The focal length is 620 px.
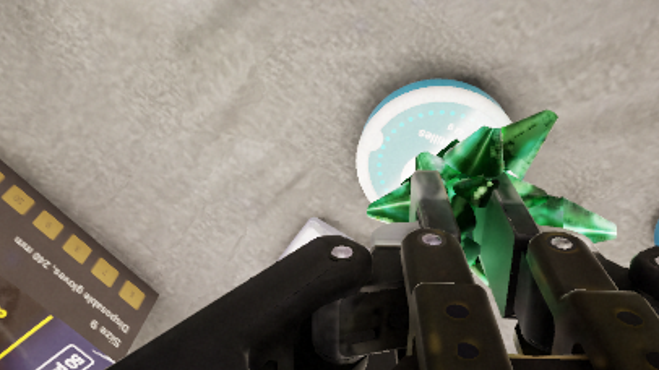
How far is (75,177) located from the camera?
0.336 meters

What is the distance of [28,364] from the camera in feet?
1.077

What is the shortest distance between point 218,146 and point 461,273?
224mm

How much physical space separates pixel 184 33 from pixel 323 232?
4.83 inches

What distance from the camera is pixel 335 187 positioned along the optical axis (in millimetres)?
324

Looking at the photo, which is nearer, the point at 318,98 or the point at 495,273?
the point at 495,273

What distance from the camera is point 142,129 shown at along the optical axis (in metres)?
0.317

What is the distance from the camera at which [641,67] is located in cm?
27.8

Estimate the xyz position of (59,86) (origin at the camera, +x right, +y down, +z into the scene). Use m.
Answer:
(-0.135, -0.049, 0.309)

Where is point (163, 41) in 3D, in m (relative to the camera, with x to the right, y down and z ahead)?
(-0.079, -0.068, 0.291)

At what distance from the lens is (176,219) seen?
1.129 feet

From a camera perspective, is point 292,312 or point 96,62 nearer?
point 292,312

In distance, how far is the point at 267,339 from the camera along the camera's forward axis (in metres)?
0.100

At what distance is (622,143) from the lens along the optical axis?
29.7cm

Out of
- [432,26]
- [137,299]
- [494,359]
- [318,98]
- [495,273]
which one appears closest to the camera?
[494,359]

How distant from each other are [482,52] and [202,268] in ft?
0.646

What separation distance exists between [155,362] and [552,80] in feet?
0.803

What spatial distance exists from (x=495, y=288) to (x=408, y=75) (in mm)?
161

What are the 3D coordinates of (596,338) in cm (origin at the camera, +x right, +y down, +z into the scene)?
(3.9, 2.2, 9.2)

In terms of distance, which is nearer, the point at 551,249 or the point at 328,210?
the point at 551,249

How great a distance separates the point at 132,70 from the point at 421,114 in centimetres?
14.2

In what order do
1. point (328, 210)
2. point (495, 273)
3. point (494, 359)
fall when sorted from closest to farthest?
point (494, 359), point (495, 273), point (328, 210)

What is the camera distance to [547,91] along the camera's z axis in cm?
28.8
